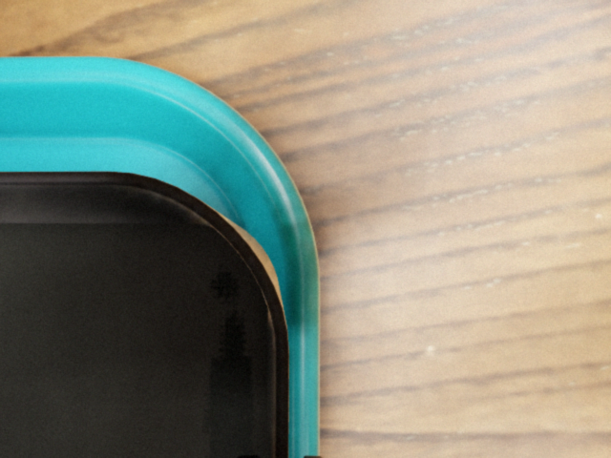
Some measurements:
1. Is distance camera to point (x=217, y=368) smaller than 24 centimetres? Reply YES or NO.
YES
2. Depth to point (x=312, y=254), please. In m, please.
0.131 metres, roughly.
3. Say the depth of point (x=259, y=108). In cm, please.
Somewhere near 14.8 centimetres.
